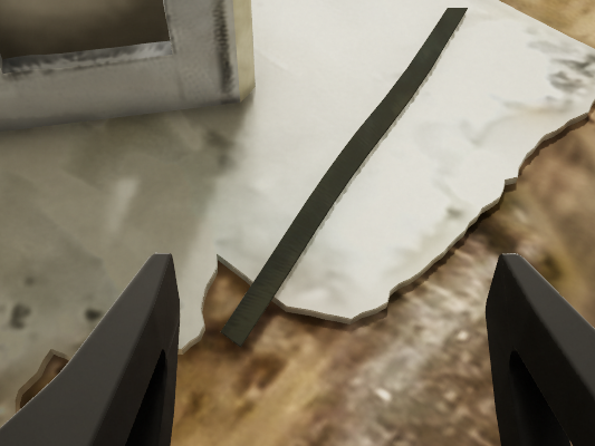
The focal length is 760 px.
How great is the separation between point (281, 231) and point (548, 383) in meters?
0.129

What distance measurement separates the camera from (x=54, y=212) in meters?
0.223

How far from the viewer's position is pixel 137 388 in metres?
0.096

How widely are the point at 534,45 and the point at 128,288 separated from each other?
202mm

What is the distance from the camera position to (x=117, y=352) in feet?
0.302

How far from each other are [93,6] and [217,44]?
0.214ft

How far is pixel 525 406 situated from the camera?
0.112m

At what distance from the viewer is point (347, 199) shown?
0.746 feet

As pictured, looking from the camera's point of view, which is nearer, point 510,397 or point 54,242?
point 510,397

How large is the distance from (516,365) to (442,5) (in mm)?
190

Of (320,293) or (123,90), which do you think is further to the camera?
(123,90)

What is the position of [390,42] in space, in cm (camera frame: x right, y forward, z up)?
(3.2, 26.4, 6.2)

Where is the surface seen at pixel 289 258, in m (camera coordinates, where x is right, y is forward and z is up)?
(-0.002, 0.213, -0.010)

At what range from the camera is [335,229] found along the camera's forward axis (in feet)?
0.726

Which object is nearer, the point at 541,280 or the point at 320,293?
the point at 541,280

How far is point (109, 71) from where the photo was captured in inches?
8.91

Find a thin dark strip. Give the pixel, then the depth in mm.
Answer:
(384,115), 243 mm

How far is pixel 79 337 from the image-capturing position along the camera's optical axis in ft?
0.660
